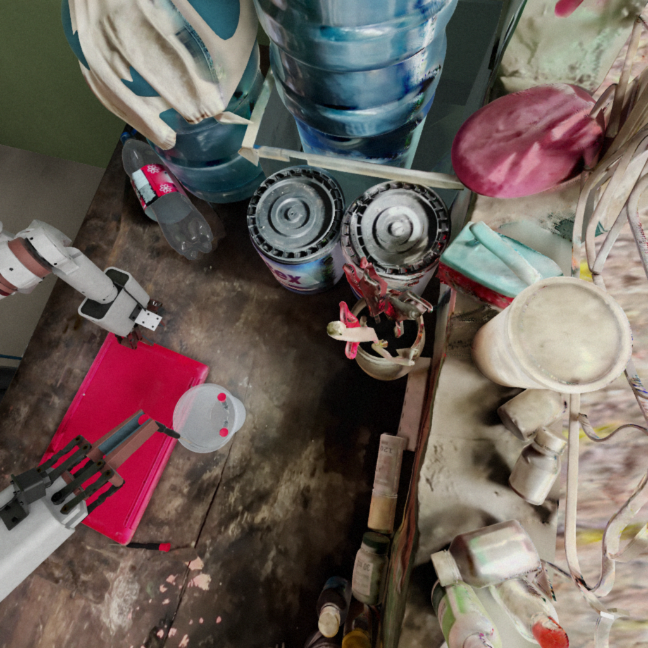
**Question:** What's the camera's distance to the cream cloth at [190, 65]? I need it in inches.
**Answer:** 17.2

**Question:** Let me know the depth of the pink round cushion at [509, 137]. I need it in inches.
**Answer:** 18.6

**Question:** Give me the range from the camera to the clear soda bottle at [164, 202]. I need it in inches.
**Answer:** 27.3

**Question:** which of the spot at [547, 615] and the yellow-lidded jar at [353, 620] does the camera see from farther away
**Answer:** yellow-lidded jar at [353, 620]

**Question:** Give me the range from the camera to the spot at [314, 644]. I need it in inches.
**Answer:** 20.7

**Question:** how far away is the spot at [447, 237] from the camera in this shot
I need it in inches.
**Answer:** 19.9

